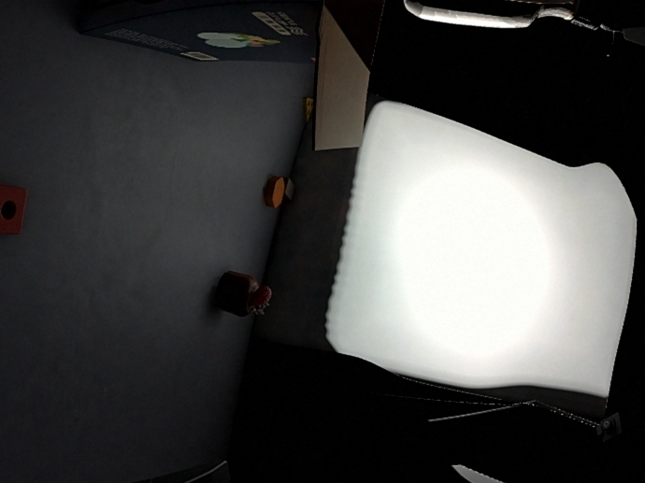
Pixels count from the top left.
Q1. In the wrist view, how should the gripper be shifted to sit in line with the brown chocolate cake @ (243,293), in inches?
A1. left by 5.4 / up by 1.0

Q2. Move the end effector until it points at point (251,181) — how far in each direction, sideways and vertical, in inches?
A2. left by 5.6 / up by 7.0

Q3. What is the distance that the fingertips are from point (112,299), in inches? Digits only.
A3. 8.8

